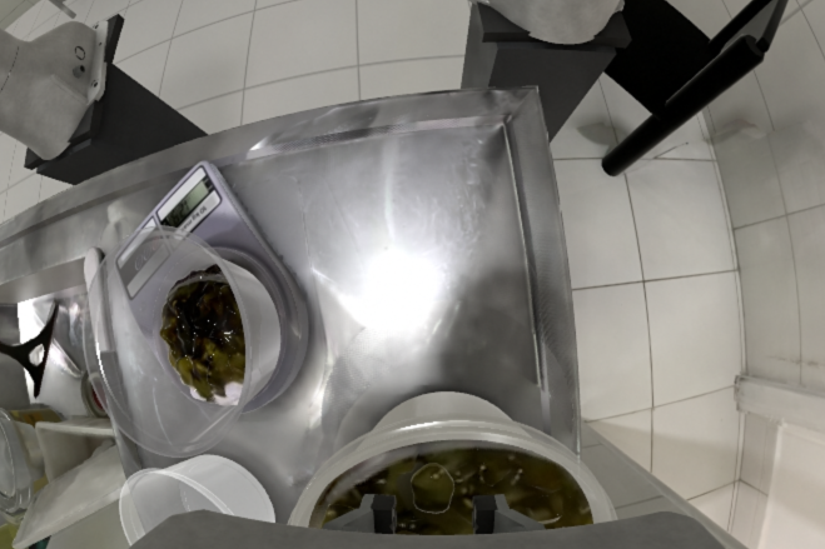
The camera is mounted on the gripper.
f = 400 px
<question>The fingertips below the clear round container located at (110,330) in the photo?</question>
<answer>Yes</answer>
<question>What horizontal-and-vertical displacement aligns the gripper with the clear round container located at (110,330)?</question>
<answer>Left 25.5 cm / up 7.5 cm</answer>
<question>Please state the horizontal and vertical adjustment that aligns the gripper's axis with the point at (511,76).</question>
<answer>Right 9.0 cm / up 36.3 cm</answer>
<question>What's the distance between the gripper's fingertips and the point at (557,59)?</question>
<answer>44.3 cm</answer>
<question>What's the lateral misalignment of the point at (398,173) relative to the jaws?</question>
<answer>Left 3.4 cm</answer>
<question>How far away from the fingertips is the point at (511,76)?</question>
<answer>44.6 cm</answer>
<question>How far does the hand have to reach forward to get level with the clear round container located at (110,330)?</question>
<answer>6.5 cm</answer>
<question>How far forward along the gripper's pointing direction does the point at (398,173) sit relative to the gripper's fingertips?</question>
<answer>17.9 cm</answer>
